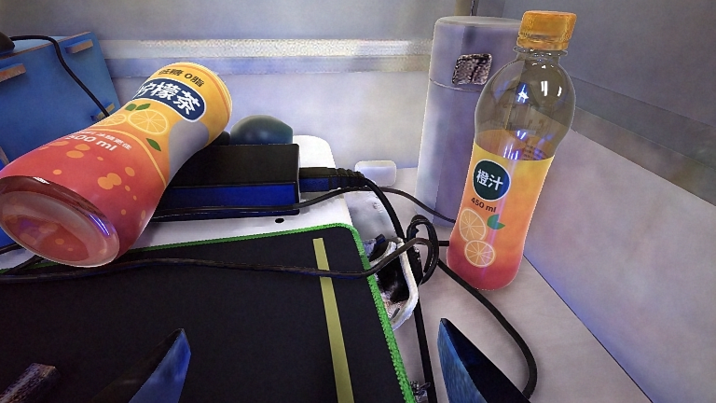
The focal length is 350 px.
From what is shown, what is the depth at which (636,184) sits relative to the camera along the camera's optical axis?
0.232 m

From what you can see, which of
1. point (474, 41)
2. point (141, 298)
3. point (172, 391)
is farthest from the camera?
point (474, 41)

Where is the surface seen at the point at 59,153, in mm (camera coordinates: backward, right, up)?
(-176, -150, 24)

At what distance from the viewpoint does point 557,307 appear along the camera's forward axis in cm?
30.0

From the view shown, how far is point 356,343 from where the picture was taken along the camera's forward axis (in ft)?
0.605

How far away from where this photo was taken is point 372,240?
0.271m

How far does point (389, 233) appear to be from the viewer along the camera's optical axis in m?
0.348

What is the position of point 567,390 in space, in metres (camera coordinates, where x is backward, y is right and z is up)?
(-0.239, 0.142, -0.128)

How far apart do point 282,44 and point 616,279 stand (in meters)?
0.390

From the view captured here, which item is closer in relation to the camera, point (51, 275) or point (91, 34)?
point (51, 275)

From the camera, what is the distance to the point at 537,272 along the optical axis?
334 millimetres

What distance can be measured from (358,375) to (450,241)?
179 mm

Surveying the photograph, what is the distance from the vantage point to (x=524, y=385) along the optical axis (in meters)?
0.241

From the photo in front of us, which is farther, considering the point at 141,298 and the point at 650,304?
the point at 650,304

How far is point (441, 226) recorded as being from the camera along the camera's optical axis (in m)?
0.394

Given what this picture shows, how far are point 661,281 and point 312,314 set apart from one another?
21.8 centimetres

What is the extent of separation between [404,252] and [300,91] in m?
0.263
